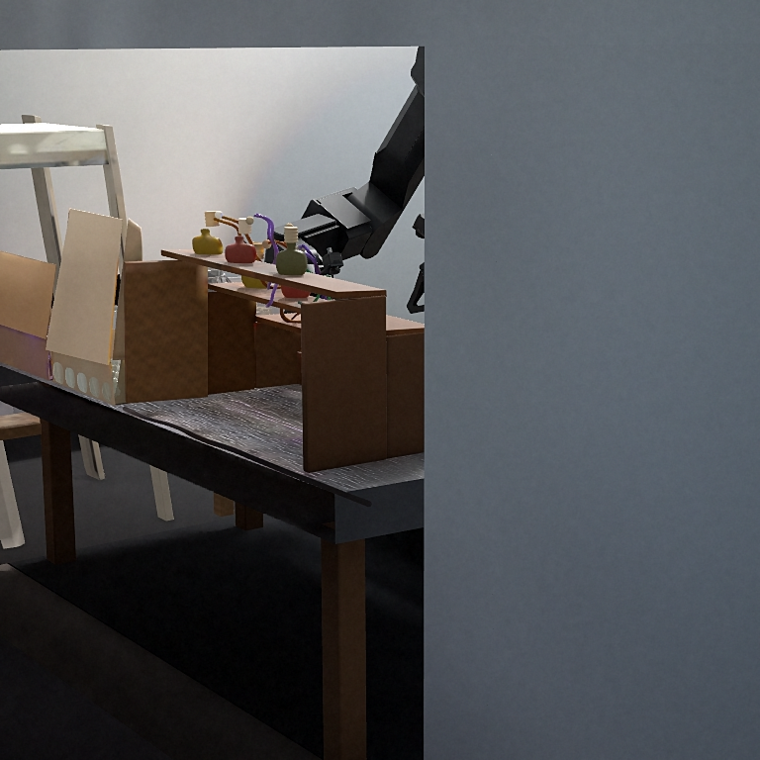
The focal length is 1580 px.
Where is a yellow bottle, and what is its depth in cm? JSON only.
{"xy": [207, 247], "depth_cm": 219.4}
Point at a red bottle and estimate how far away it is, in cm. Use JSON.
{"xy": [249, 256], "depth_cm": 210.9}
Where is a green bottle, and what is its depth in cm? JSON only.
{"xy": [297, 265], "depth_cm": 200.3}
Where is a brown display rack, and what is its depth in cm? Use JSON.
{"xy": [172, 322], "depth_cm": 225.7}
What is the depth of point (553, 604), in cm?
151.4
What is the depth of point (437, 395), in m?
1.620
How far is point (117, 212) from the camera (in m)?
2.854
